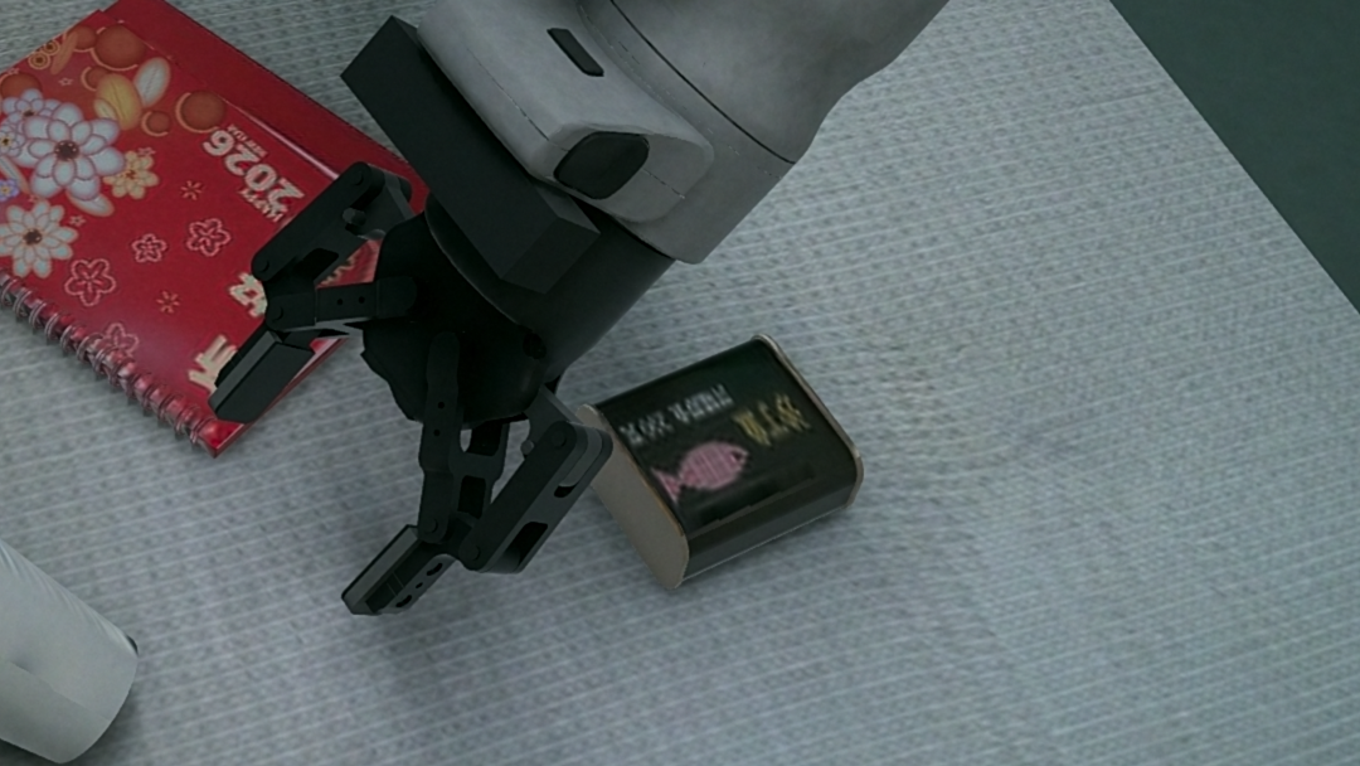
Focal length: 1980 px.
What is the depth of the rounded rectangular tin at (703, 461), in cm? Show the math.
True size: about 10.2 cm
Opposite edges: (605, 507), (824, 405)
Apparent size = sqrt((824 - 605)^2 + (507 - 405)^2) = 242 px
Distance = focal length * true size / apparent size = 1980 * 10.2 / 242 = 83.5 cm
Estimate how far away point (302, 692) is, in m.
0.768
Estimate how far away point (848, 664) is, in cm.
81.5
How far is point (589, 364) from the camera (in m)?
0.883
